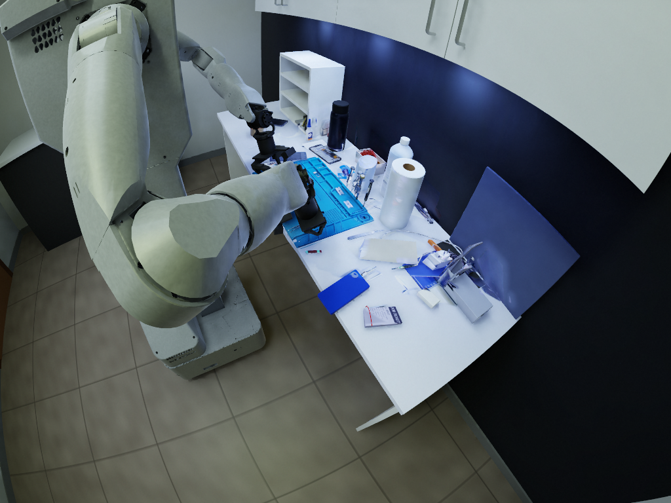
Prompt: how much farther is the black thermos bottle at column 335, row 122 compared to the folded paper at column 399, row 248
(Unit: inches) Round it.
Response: Around 12 in deeper.

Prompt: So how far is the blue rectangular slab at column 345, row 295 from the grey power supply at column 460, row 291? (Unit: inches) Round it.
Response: The distance is about 14 in.

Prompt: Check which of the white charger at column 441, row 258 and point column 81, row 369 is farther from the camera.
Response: I think point column 81, row 369.

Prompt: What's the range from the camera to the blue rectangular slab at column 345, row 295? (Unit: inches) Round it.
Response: Its depth is about 32 in.

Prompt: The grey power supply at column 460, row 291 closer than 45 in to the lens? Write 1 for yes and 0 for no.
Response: 1

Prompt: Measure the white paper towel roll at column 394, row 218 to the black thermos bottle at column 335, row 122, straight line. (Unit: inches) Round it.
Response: The distance is about 21 in.

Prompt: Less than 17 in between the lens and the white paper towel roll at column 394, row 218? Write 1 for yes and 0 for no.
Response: 0

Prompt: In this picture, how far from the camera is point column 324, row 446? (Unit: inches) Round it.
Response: I'd say 44 in.

